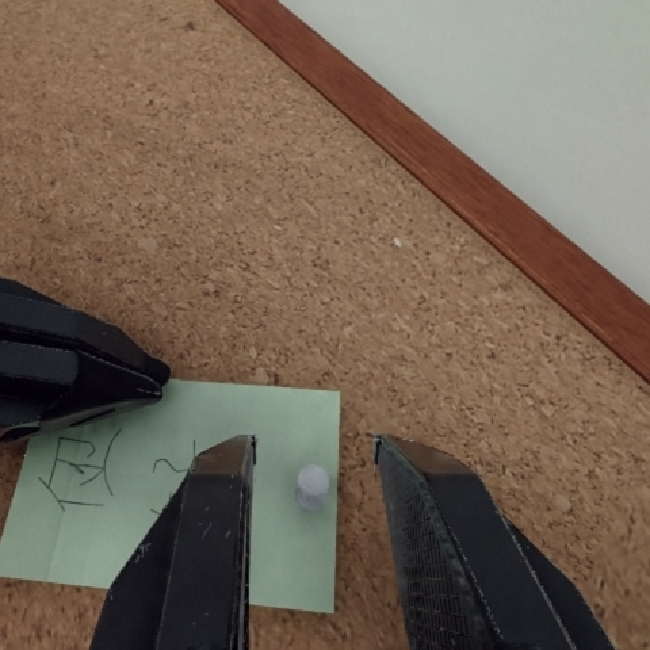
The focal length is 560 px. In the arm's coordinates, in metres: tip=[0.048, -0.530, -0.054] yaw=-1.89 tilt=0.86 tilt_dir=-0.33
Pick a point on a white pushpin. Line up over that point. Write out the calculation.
White pushpin: at (306, 499)
Where the gripper would land: (307, 471)
Offset right in the image: about -0.001 m
Offset up in the image: about -0.004 m
Image right, in the arm's axes = (cos(yaw), sin(yaw)) = (cos(-1.89), sin(-1.89)) = (-0.314, -0.949)
Image up, in the arm's axes = (-sin(yaw), cos(yaw)) = (0.949, -0.314)
Move = offset right * image right + offset up * image up = -0.001 * (-0.314, -0.949) + (-0.004) * (0.949, -0.314) = (-0.003, 0.002) m
Goal = tip + move = (0.048, -0.530) + (-0.003, 0.002) = (0.045, -0.528) m
Distance to move = sqrt((-0.003)^2 + 0.002^2) = 0.004 m
Already lined up (within 0.02 m)? 0.004 < 0.02, so yes
